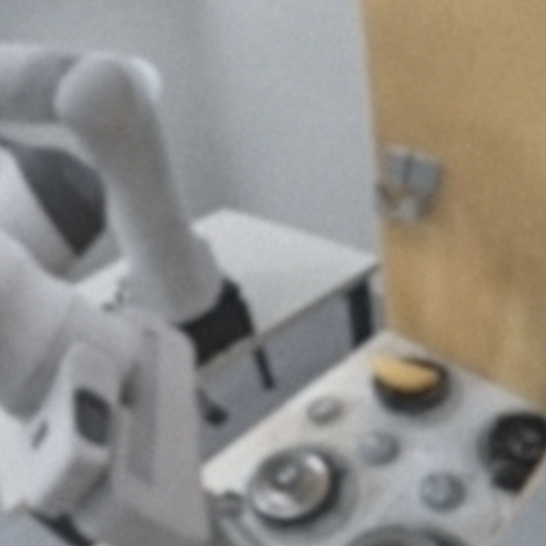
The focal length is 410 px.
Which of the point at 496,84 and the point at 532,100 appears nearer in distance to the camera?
the point at 532,100

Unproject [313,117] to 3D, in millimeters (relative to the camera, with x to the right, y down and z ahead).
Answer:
(164, -727, 1818)

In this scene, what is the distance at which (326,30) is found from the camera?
1.517m

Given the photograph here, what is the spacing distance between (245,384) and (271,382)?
13.9 centimetres

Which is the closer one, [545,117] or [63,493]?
[63,493]

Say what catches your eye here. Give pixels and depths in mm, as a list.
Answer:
- silver pot cover (291, 476): 377 mm

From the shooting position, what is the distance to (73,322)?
0.206 metres

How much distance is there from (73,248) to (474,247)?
1.273 feet

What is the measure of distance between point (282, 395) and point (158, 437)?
4.397 ft

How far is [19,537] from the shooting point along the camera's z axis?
1.136 m

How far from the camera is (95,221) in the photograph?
29.2 centimetres

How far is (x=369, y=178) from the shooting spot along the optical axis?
170.8 cm

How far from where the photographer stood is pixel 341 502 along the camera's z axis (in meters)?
0.367

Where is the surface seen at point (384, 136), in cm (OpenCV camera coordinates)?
(12.3, -16.4, 45.3)

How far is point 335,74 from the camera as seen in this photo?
5.229 feet

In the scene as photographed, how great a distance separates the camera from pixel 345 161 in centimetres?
178.3

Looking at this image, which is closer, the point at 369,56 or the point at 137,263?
the point at 369,56

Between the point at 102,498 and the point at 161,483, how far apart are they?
4.0 centimetres
